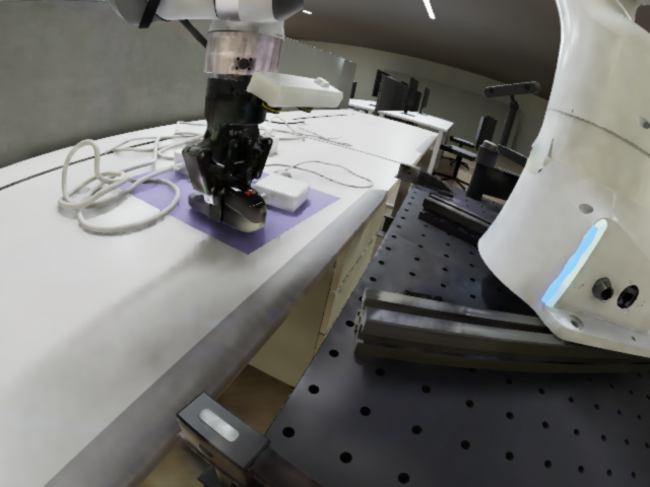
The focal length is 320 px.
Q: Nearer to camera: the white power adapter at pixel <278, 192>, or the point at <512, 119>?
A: The white power adapter at pixel <278, 192> is nearer the lens.
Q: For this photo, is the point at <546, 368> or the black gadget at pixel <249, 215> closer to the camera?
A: The closer one is the point at <546, 368>.
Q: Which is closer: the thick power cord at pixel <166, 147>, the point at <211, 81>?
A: I'd say the point at <211, 81>.
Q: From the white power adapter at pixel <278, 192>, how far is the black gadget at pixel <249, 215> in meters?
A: It's about 0.110 metres.
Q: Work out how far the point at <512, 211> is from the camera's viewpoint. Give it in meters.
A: 0.231 metres, roughly.
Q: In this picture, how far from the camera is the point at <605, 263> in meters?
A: 0.165 metres.
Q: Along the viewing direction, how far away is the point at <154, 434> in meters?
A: 0.161 metres, roughly.
